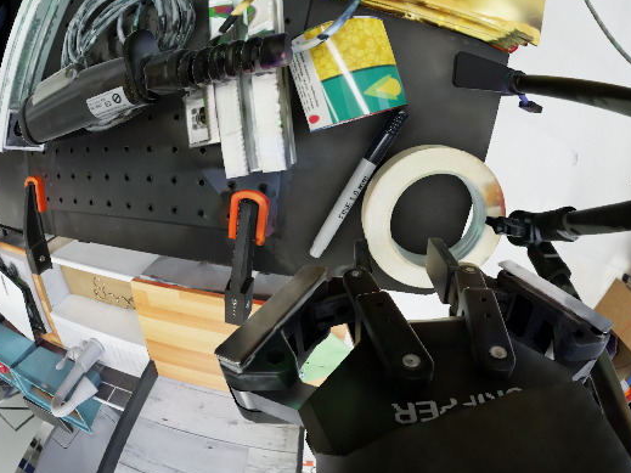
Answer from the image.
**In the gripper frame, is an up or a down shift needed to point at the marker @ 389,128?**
up

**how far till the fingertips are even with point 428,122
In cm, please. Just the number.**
7.5

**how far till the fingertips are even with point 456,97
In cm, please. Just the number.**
7.5

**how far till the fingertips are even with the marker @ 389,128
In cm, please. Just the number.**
6.1

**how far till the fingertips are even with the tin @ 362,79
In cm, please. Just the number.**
1.0

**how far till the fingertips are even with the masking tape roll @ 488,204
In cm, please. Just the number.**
5.0

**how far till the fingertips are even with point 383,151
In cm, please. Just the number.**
6.2

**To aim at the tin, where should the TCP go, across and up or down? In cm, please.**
left 2.0, up 9.5

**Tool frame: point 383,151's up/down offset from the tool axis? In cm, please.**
up 5.0

